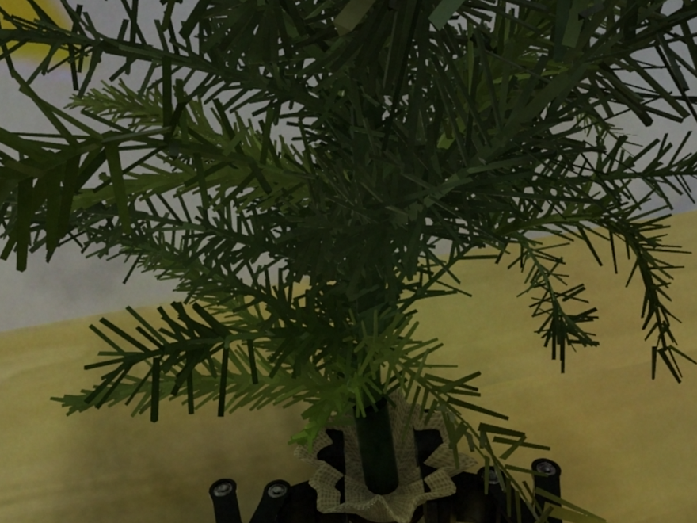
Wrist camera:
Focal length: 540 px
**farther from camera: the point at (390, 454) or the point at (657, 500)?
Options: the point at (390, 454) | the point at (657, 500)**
the point at (657, 500)

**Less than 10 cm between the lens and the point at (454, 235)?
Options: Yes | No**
Yes

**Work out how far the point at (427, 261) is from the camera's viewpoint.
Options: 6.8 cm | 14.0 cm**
14.0 cm

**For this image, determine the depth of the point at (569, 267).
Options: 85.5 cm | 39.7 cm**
39.7 cm

